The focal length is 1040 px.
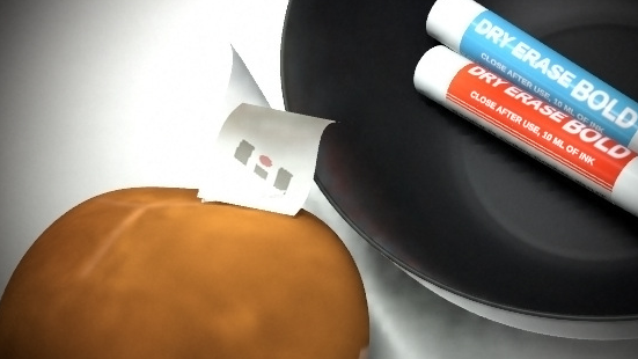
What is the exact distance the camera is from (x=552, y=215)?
1.041 ft

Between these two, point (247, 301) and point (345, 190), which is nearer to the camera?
point (247, 301)

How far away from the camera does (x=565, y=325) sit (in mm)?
243

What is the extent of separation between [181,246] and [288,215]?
30mm

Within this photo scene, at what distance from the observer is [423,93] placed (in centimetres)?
33.6

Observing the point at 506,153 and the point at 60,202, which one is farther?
the point at 60,202

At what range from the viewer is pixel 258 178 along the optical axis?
263 millimetres

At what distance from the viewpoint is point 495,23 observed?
1.065 ft

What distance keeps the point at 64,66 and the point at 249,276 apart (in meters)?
0.189

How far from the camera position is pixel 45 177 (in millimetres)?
383

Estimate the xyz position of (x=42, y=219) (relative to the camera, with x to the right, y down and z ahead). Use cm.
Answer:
(-9.9, 1.4, 37.5)

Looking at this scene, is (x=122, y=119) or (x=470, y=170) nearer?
(x=470, y=170)

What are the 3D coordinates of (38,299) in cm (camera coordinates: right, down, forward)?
(-6.7, 2.9, 24.9)

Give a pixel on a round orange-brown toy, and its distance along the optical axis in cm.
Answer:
(185, 321), 24.2 cm

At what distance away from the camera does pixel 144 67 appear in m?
0.396

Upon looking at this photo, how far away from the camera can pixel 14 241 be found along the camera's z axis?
14.71 inches

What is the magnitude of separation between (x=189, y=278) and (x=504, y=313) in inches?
2.95

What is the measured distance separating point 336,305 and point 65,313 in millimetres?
66
